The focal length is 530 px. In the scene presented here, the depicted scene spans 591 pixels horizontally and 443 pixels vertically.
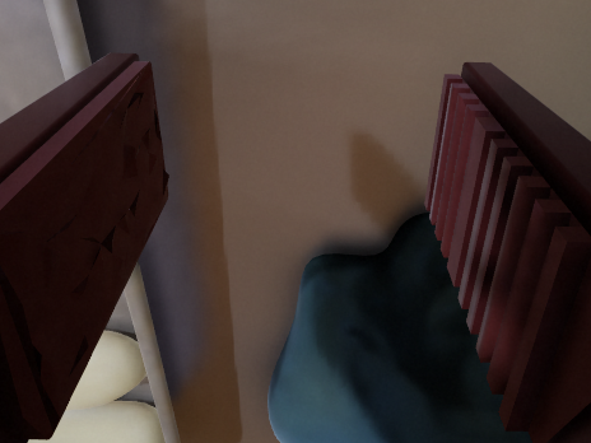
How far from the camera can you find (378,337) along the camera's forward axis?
191mm

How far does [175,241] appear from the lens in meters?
0.193

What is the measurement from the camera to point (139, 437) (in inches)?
9.38

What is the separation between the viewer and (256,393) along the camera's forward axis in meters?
0.265

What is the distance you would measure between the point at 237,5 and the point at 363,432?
6.51 inches

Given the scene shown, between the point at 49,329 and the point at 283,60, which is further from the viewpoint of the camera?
the point at 283,60

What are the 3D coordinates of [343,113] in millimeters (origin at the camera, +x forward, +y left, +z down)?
(155, -14, -32)

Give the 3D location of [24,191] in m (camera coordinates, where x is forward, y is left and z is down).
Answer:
(0.041, 0.020, -0.002)

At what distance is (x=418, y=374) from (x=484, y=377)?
0.91 inches

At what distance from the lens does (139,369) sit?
0.210m

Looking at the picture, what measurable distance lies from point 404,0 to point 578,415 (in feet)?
0.381

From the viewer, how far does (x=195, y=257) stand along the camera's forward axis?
19.9 centimetres

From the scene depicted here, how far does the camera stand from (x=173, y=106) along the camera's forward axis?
0.508 feet

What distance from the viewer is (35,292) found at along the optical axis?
42mm

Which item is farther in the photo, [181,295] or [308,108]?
[181,295]

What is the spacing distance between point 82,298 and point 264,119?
0.113m

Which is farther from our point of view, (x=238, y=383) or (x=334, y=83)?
(x=238, y=383)

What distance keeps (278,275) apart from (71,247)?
158 millimetres

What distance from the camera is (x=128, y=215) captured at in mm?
62

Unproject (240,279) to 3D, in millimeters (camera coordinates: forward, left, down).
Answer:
(206, 21, 22)

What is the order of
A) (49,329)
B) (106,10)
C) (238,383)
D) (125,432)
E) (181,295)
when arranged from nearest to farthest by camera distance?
(49,329)
(106,10)
(181,295)
(125,432)
(238,383)

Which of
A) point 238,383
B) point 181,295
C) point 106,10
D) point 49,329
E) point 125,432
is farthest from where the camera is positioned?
point 238,383

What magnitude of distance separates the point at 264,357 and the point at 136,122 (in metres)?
0.191
